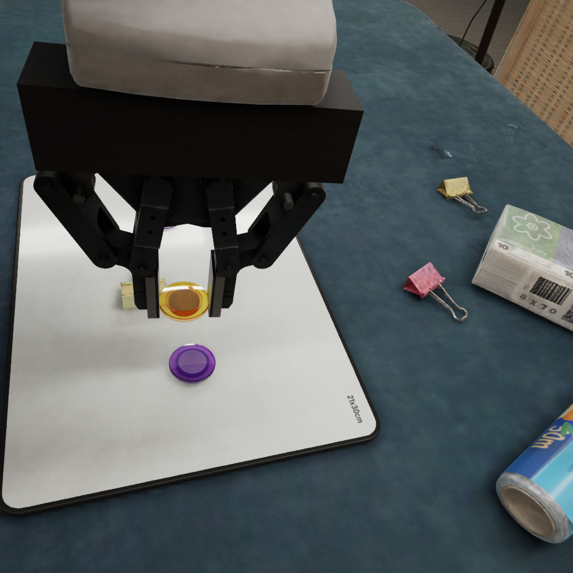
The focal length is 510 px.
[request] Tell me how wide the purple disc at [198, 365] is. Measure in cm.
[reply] 3.0 cm
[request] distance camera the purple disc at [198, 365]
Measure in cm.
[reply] 33.7 cm
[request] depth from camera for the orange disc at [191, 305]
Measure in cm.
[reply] 30.5 cm
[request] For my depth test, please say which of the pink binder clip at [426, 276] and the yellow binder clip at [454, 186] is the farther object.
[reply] The yellow binder clip
